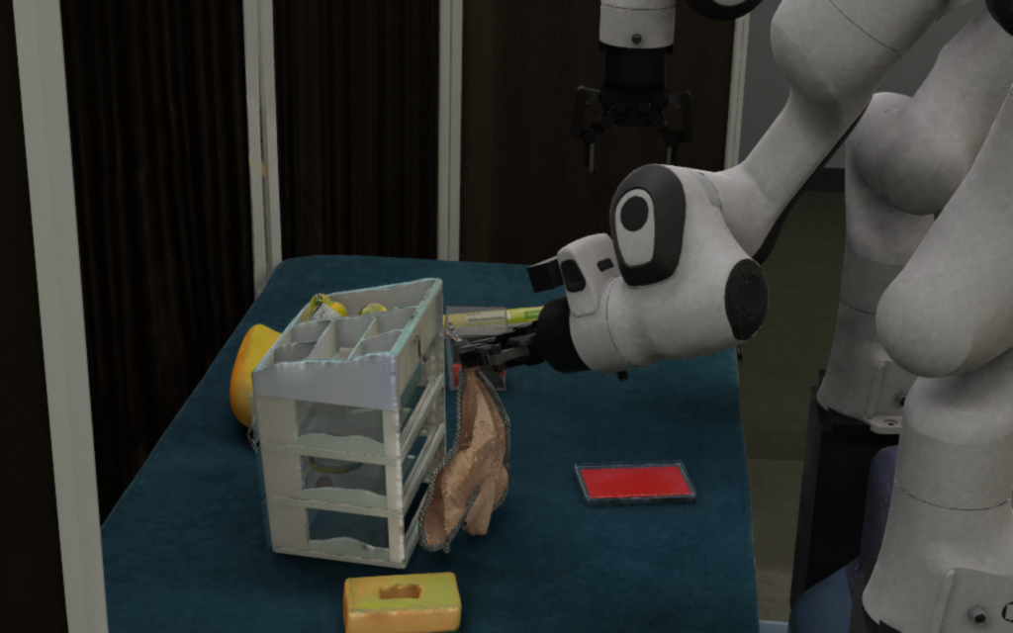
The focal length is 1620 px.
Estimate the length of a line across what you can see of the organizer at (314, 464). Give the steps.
True size ≈ 30.9 cm
Opposite edges: (345, 290), (350, 562)
Size in the image = sqrt((350 - 345)^2 + (562 - 290)^2) = 272 px
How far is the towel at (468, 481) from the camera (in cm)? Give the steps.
True size ≈ 16.0 cm
Opposite edges: (454, 536), (493, 387)
Size in the image = sqrt((493 - 454)^2 + (536 - 387)^2) = 154 px
Distance = focal length * true size / size in the image = 1620 * 16.0 / 154 = 168.3 cm
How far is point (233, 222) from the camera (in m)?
2.51
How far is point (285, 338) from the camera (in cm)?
171.7
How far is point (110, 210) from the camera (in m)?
2.36
